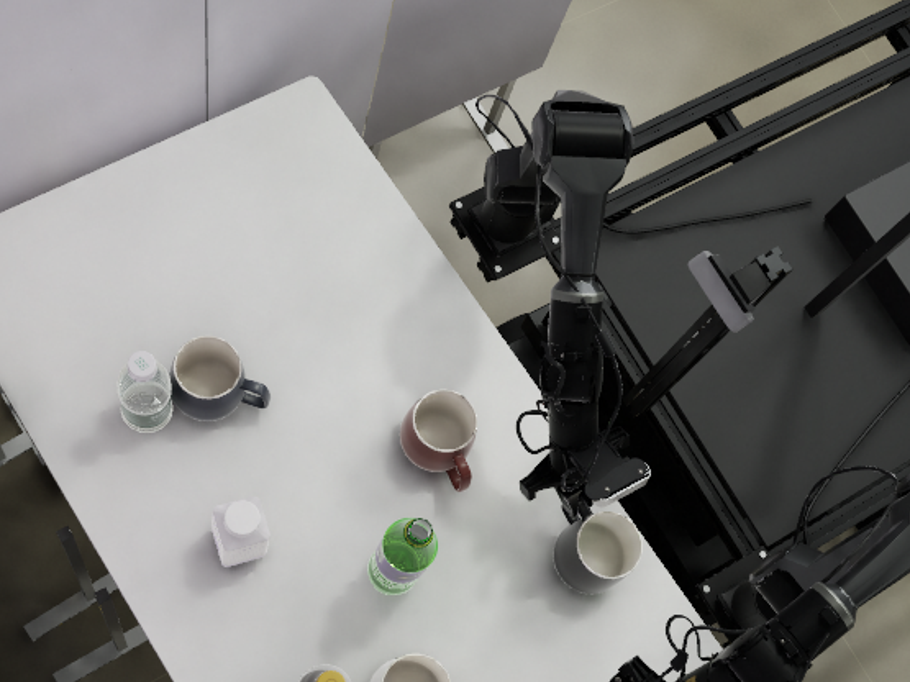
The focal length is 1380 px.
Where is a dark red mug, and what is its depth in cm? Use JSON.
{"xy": [436, 420], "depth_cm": 174.8}
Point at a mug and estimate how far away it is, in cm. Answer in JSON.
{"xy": [607, 538], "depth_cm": 173.9}
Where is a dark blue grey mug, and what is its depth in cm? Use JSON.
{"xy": [218, 379], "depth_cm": 170.9}
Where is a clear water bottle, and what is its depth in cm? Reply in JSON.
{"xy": [143, 407], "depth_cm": 157.4}
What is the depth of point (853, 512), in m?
1.875
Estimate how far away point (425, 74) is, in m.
2.315
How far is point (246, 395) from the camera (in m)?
1.692
